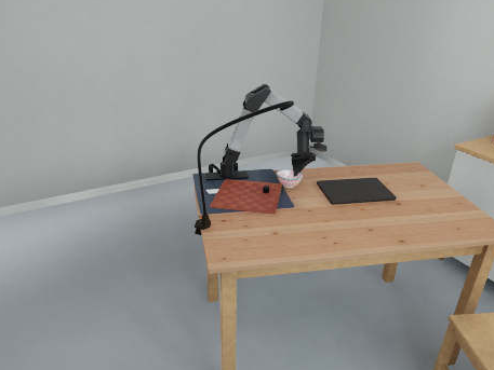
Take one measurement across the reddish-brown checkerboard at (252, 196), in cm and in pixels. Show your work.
Real span ~ 27.4 cm
Edge pixels: (216, 193), (278, 199)
Apparent span = sqrt((278 - 216)**2 + (199 - 193)**2) = 62 px
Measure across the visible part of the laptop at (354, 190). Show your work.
Real span ~ 31.1 cm
Edge pixels: (323, 192), (389, 188)
Apparent span = sqrt((389 - 323)**2 + (192 - 188)**2) = 66 px
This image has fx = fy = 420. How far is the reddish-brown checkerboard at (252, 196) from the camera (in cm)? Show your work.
Distance from the camera = focal length * real span / apparent span = 420 * 27.4 / 62 = 185.6 cm
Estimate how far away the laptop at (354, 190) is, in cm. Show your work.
Distance from the camera = focal length * real span / apparent span = 420 * 31.1 / 66 = 197.9 cm
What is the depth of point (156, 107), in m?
3.281
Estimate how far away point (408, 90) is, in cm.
312.9
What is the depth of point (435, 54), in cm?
287.5
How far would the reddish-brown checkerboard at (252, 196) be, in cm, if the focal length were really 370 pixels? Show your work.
Distance from the camera = focal length * real span / apparent span = 370 * 27.4 / 62 = 163.5 cm
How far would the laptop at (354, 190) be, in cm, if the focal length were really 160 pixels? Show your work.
Distance from the camera = focal length * real span / apparent span = 160 * 31.1 / 66 = 75.4 cm
